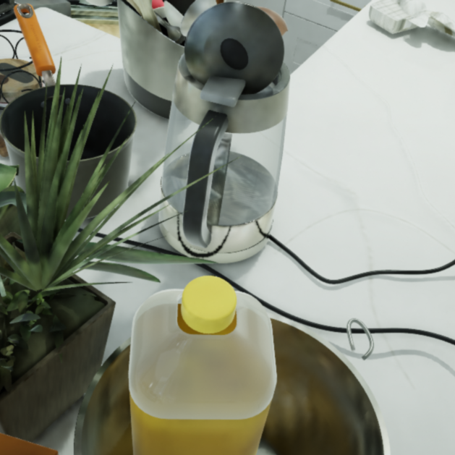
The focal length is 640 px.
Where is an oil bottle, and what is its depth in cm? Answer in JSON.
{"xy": [181, 348], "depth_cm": 45.8}
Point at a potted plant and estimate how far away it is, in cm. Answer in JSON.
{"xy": [14, 320], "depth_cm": 54.1}
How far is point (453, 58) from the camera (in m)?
1.33
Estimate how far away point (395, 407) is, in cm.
71.3
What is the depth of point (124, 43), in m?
1.02
